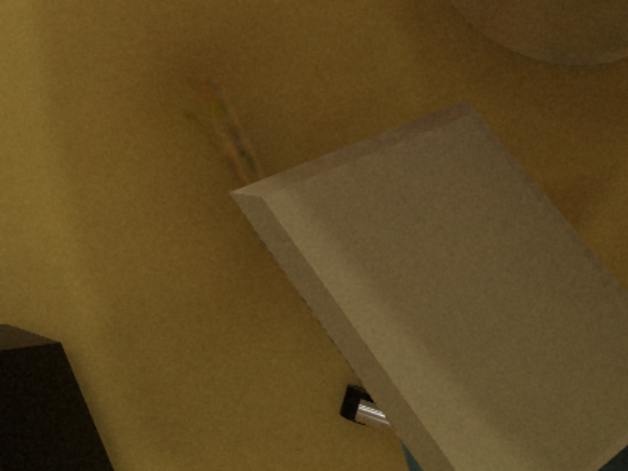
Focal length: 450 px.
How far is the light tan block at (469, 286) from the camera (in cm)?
15.3
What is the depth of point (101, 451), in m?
0.651
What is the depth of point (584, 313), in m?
0.151
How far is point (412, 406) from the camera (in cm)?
14.4
